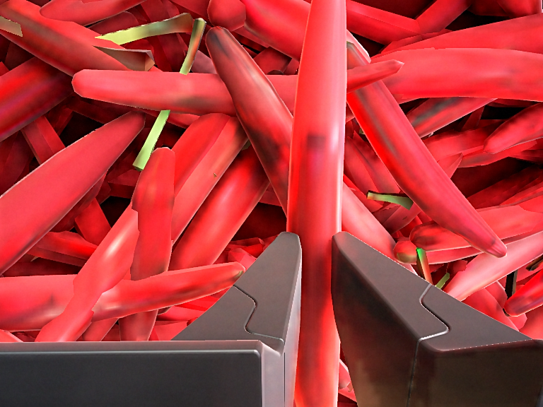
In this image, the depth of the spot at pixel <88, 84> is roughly 12.8 cm.
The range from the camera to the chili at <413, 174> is 15.7 cm.
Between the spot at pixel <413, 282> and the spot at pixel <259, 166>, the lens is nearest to the spot at pixel <413, 282>.
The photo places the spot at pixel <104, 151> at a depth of 13.8 cm.
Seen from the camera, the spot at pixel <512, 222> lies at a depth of 17.7 cm.
